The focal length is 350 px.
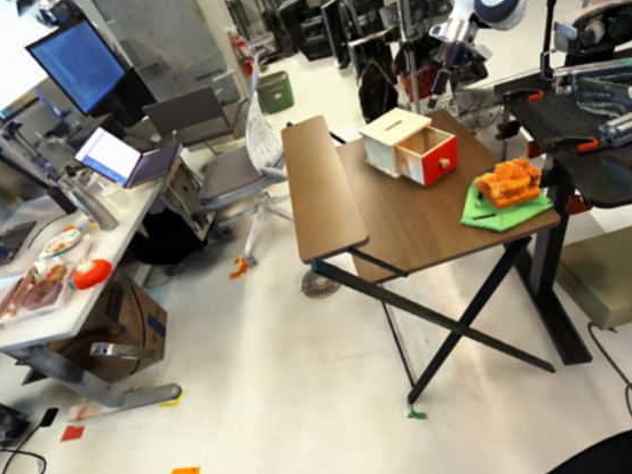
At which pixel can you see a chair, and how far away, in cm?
(236, 167), 187.2 cm

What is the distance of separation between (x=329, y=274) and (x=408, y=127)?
1.693 ft

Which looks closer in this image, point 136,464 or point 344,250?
point 344,250

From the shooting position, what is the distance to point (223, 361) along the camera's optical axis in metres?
1.593

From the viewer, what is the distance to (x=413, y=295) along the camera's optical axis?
5.033 ft

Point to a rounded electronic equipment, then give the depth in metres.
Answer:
[621, 23], 0.858 metres

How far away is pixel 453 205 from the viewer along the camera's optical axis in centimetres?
85.0

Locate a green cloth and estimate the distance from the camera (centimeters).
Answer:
[479, 212], 80.6 centimeters

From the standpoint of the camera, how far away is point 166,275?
2.171m

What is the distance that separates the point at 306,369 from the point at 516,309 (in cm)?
87.7

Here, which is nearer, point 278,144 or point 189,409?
point 189,409

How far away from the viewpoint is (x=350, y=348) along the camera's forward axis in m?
1.445

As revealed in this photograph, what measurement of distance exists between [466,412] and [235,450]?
845 millimetres

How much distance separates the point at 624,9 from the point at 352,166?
0.774 m

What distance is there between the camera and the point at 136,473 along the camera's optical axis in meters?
1.344

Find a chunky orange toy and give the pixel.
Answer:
(497, 190)

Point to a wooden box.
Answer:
[386,151]

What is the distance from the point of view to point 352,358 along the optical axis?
4.627ft

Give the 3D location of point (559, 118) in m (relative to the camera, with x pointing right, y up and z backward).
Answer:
(0.595, 0.289, -0.847)

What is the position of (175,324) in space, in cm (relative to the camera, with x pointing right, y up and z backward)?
(-73.2, -46.0, -184.9)

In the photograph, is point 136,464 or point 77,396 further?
point 77,396

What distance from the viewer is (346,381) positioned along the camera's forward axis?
1.349m
